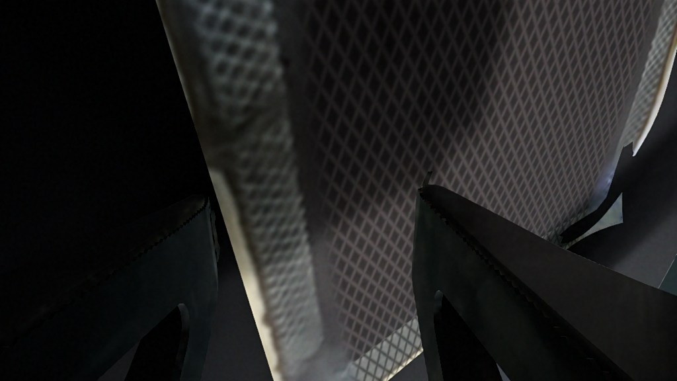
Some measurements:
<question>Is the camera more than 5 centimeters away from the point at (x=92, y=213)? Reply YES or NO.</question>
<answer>YES.</answer>
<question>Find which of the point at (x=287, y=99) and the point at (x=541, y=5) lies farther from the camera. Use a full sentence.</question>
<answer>Of the point at (x=287, y=99) and the point at (x=541, y=5), the more distant from the viewpoint is the point at (x=541, y=5).</answer>
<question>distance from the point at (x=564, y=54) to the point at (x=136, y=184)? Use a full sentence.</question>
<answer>The point at (x=136, y=184) lies at a distance from the point at (x=564, y=54) of about 10 centimeters.</answer>
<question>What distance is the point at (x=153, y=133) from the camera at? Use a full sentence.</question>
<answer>The point at (x=153, y=133) has a depth from the camera of 7 centimeters.</answer>
